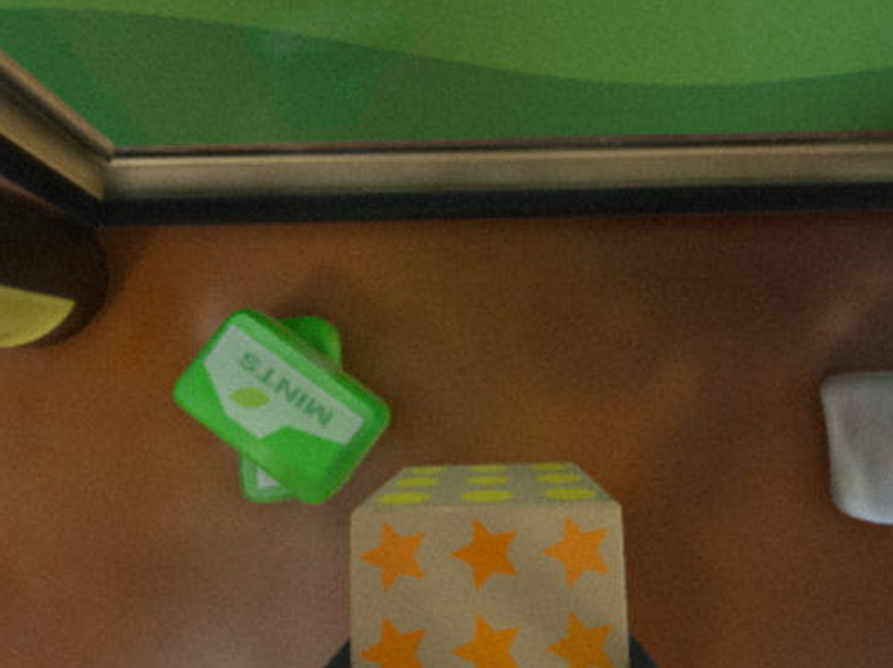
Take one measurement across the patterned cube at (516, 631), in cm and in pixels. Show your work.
Physical size ~ 5.4 cm
Edges: (350, 636), (626, 628)
Size in the image = sqrt((626 - 350)**2 + (636 - 628)**2) = 276 px
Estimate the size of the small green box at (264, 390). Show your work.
Physical size ~ 8.4 cm
Edges: (206, 345), (359, 463)
Size in the image = sqrt((359 - 206)**2 + (463 - 345)**2) = 193 px
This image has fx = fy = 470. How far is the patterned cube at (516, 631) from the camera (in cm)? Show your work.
Distance = focal length * physical size / size in the image = 470 * 5.4 / 276 = 9.2 cm
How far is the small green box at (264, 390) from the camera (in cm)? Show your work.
Distance = focal length * physical size / size in the image = 470 * 8.4 / 193 = 20.5 cm
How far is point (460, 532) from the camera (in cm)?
9.3
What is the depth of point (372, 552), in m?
0.09
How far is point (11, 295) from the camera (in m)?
0.20
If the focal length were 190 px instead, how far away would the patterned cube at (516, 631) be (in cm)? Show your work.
Distance = focal length * physical size / size in the image = 190 * 5.4 / 276 = 3.7 cm
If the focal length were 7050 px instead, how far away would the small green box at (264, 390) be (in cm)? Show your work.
Distance = focal length * physical size / size in the image = 7050 * 8.4 / 193 = 306.8 cm
